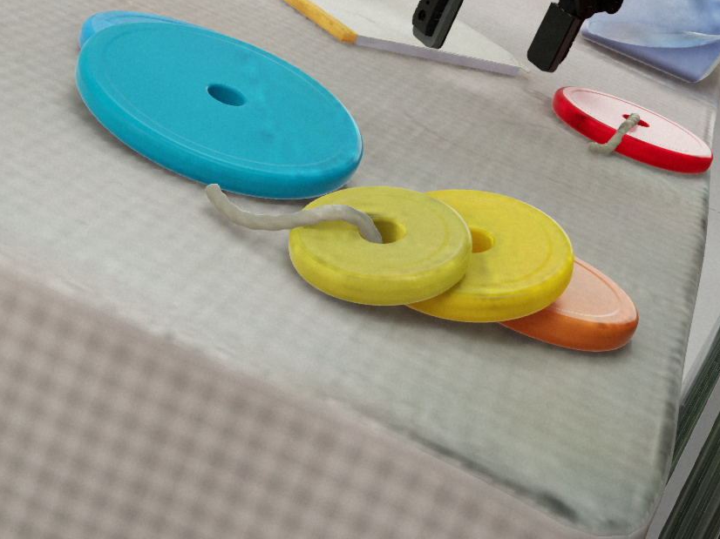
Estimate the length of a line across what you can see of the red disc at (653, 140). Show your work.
True size ≈ 9.5 cm
Endpoints: (551, 107), (711, 160)
Size in pixels = √((711 - 551)² + (160 - 107)²) = 169 px
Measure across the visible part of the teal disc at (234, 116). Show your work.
True size ≈ 11.6 cm
Endpoints: (77, 58), (359, 163)
Size in pixels = √((359 - 77)² + (163 - 58)²) = 301 px
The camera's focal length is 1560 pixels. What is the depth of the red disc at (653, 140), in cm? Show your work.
Depth = focal length × true size / size in pixels = 1560 × 9.5 / 169 = 87.7 cm
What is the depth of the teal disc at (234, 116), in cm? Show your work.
Depth = focal length × true size / size in pixels = 1560 × 11.6 / 301 = 60.1 cm
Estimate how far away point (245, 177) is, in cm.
57.7
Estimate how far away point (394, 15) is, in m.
0.959
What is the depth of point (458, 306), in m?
0.529
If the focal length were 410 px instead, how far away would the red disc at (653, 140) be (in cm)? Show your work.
Depth = focal length × true size / size in pixels = 410 × 9.5 / 169 = 23.0 cm
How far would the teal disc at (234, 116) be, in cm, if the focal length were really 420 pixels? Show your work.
Depth = focal length × true size / size in pixels = 420 × 11.6 / 301 = 16.2 cm
